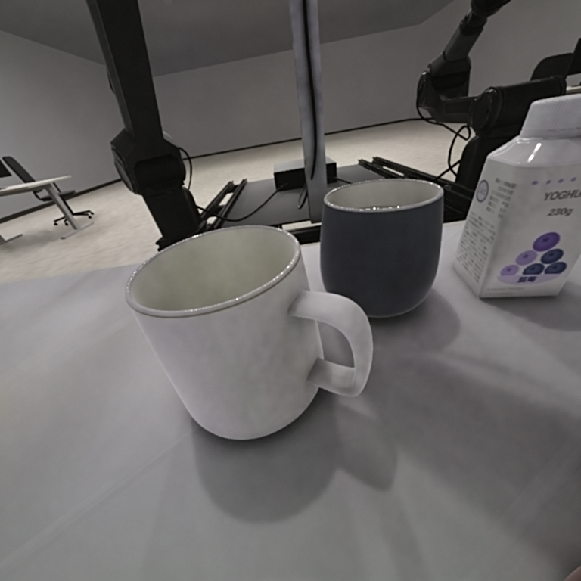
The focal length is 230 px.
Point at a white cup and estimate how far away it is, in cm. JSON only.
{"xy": [235, 371], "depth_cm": 9.6}
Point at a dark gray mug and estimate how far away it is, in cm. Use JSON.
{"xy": [377, 234], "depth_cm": 14.4}
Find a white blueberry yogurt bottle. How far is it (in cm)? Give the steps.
Location: (525, 218)
Endpoints: (516, 137), (516, 296)
Size in pixels = 296 - 137 = 159 px
Actual size ~ 11.2 cm
Distance from the camera = focal length * actual size / size in pixels = 230 * 11.2 / 159 = 16.2 cm
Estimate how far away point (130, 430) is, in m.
0.143
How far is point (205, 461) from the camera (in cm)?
12.3
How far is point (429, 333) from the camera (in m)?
0.169
